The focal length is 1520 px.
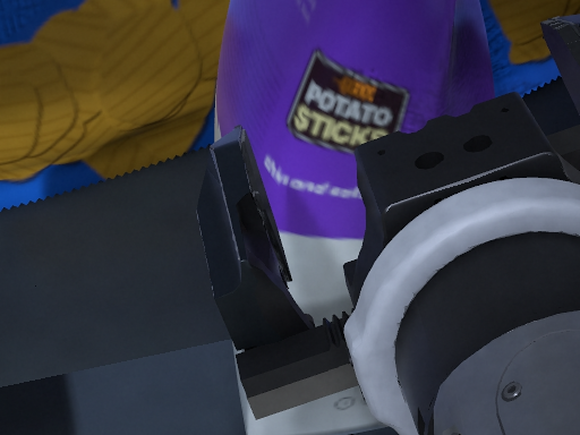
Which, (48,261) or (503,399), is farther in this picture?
(48,261)

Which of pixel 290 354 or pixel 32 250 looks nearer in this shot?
pixel 290 354

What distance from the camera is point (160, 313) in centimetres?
60.0

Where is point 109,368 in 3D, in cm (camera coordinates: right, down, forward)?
(-6.9, 5.8, 58.1)

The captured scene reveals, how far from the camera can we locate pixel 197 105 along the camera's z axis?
0.651 m

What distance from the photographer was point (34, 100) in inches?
24.26

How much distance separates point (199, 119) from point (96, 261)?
82 millimetres

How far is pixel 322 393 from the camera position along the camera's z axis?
0.328m

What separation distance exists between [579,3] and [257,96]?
250 mm

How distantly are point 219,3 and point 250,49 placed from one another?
0.509 ft

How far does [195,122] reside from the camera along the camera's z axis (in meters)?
0.661

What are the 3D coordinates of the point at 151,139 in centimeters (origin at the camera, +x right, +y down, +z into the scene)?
(-6.0, -3.3, 65.7)

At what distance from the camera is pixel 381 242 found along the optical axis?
29.5cm

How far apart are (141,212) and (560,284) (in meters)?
0.390

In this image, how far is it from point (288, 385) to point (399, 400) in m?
0.036

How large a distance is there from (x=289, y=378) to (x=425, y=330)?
5.6 cm

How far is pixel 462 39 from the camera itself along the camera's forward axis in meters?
0.402

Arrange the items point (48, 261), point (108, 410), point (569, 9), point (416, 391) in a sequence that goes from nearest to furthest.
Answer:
point (416, 391) → point (108, 410) → point (48, 261) → point (569, 9)

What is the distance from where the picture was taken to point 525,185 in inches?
11.17

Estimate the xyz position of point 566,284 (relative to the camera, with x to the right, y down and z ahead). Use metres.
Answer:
(0.049, 0.012, 0.267)

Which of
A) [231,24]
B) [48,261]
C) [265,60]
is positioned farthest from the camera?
[48,261]

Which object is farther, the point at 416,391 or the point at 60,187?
the point at 60,187

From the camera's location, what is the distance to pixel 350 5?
417 millimetres
